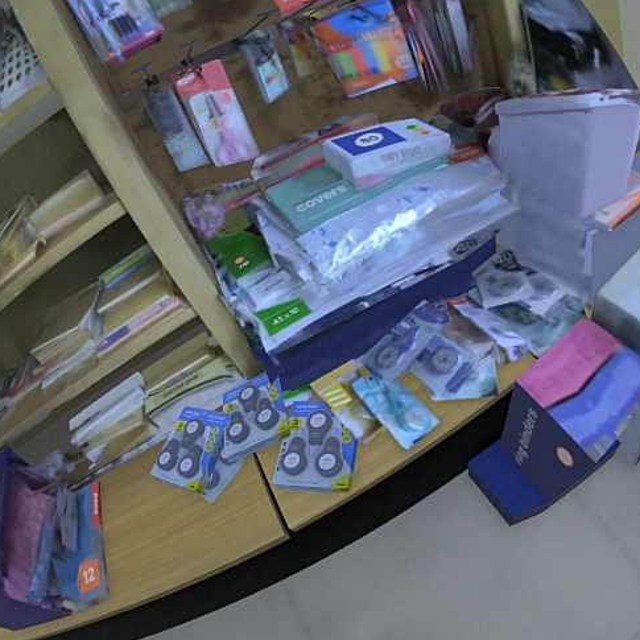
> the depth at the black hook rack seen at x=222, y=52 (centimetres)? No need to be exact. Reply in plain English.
Roughly 62 cm.
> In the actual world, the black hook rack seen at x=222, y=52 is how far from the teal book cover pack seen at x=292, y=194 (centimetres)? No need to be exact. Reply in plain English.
It's about 33 cm.
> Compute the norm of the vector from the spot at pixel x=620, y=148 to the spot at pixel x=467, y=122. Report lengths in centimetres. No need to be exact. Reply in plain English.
Estimated: 30 cm.
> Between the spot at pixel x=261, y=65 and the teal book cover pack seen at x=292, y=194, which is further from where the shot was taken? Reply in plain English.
The teal book cover pack seen at x=292, y=194 is the farther one.
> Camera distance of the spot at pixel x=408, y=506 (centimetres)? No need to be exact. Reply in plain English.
Depth: 71 cm.
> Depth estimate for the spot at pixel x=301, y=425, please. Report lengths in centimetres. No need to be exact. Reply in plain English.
Estimated at 65 cm.
